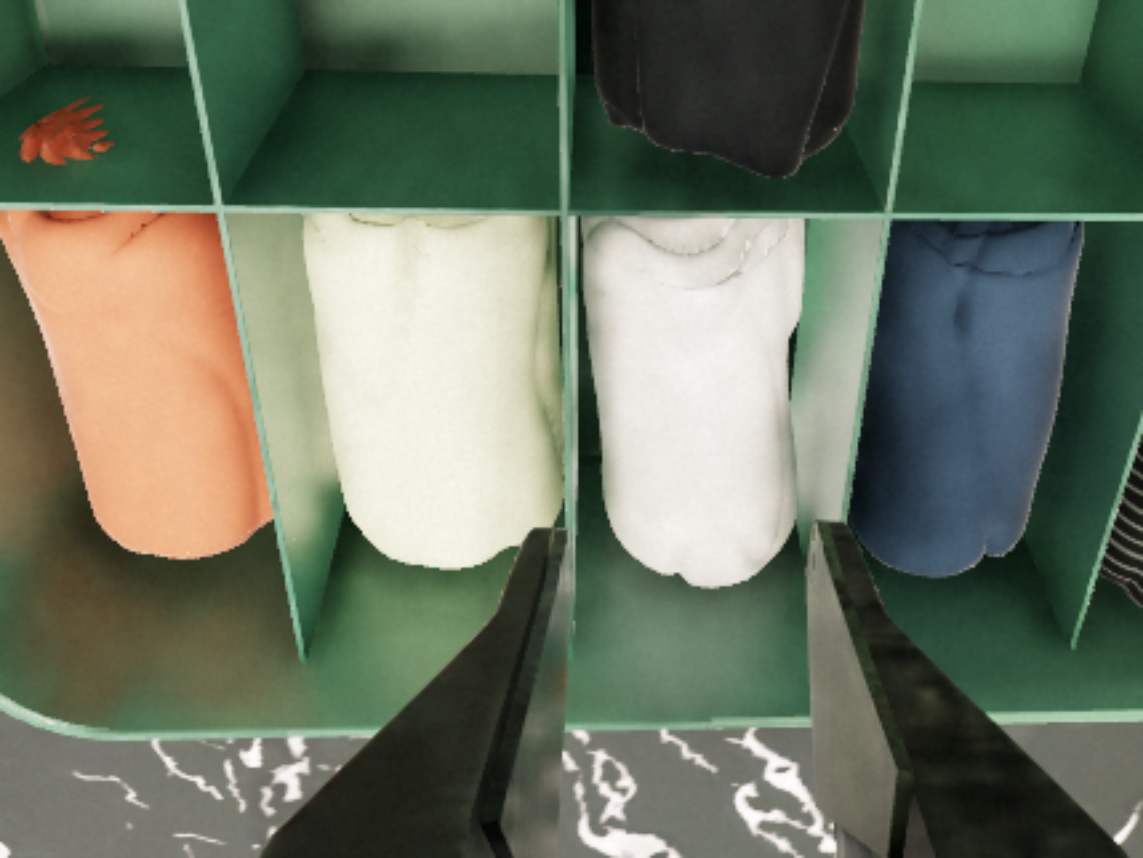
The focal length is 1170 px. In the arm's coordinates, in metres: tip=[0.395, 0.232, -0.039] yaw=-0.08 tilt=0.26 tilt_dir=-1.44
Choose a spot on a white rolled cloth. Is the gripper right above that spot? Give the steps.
White rolled cloth: pixel (667, 454)
Going straight down, the gripper lands at: (664, 393)
Gap right in the image: about 0.001 m
Gap up in the image: about -0.019 m
Image right, in the arm's axes = (cos(yaw), sin(yaw)) = (cos(-0.08), sin(-0.08)) = (0.997, -0.080)
Image up, in the arm's axes = (-sin(yaw), cos(yaw)) = (0.080, 0.997)
Move = gap right * image right + gap up * image up = 0.001 * (0.997, -0.080) + (-0.019) * (0.080, 0.997) = (-0.001, -0.019) m
Goal = tip + move = (0.395, 0.232) + (-0.001, -0.019) = (0.394, 0.213) m
Distance to move = sqrt((-0.001)^2 + (-0.019)^2) = 0.019 m
Lined up (within 0.02 m)? 0.019 < 0.02, so yes
